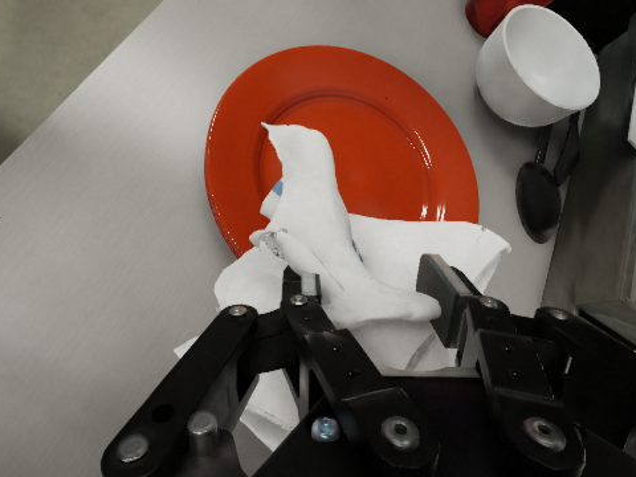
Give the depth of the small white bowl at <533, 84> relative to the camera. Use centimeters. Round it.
About 49 cm
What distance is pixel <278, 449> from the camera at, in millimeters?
About 75 mm
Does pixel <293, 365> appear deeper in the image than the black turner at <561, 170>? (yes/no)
No
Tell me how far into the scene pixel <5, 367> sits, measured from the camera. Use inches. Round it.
About 10 in
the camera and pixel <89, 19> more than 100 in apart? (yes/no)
No
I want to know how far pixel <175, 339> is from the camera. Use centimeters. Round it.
About 29 cm
